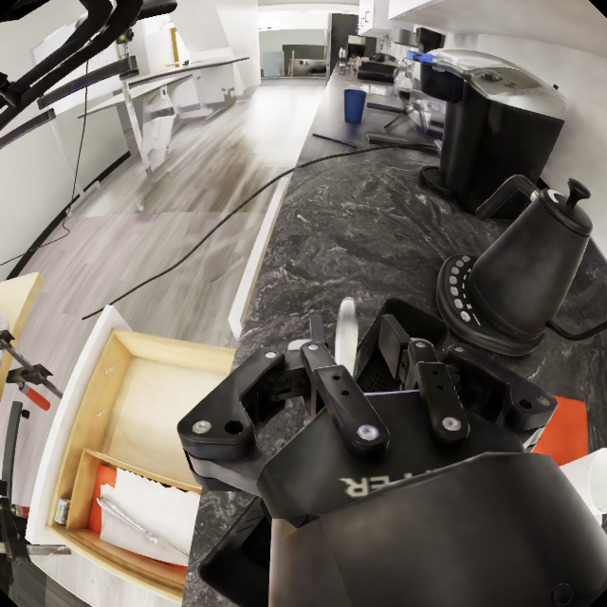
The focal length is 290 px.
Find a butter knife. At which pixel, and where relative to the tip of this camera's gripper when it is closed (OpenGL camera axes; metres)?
[115,510], offset (-0.317, -0.302, -0.121)

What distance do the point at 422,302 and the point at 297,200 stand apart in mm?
303

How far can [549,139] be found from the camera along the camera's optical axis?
1.126 feet

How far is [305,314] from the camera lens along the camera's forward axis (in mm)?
362

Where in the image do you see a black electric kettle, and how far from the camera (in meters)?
(526, 297), 0.259 meters

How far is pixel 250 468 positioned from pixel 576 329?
55.6 centimetres

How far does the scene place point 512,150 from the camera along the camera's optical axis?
1.236 feet

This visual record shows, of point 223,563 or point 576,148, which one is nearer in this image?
point 223,563

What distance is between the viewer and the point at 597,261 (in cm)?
32.6

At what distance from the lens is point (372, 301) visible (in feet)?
1.230

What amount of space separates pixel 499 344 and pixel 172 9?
72.3cm

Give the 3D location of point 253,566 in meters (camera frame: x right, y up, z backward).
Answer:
(-0.042, -0.224, -0.169)

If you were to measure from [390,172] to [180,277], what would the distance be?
53.19 inches

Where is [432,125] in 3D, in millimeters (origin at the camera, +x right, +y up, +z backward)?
(443, 612, -788)

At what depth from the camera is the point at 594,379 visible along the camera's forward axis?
0.278m

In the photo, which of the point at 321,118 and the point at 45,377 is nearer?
the point at 45,377

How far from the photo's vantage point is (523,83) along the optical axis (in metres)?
0.281

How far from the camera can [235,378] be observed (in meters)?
0.099

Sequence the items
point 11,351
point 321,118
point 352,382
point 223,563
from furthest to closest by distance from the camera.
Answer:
point 321,118
point 11,351
point 223,563
point 352,382
